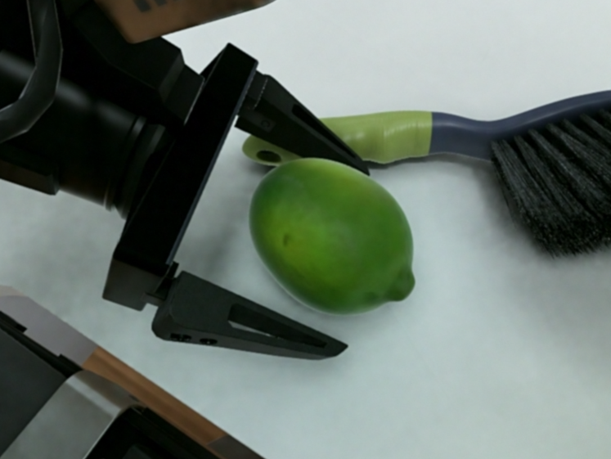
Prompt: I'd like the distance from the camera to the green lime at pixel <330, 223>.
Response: 13.6 cm

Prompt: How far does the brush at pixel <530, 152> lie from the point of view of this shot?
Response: 18.5 cm

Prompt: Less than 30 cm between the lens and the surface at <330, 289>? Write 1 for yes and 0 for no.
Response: 1

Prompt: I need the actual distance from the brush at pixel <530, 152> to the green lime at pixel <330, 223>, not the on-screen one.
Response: 11.9 cm

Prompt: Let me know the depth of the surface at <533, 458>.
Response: 14.0 cm

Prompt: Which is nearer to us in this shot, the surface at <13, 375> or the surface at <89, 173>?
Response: the surface at <89, 173>

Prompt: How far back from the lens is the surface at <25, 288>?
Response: 21.1 cm

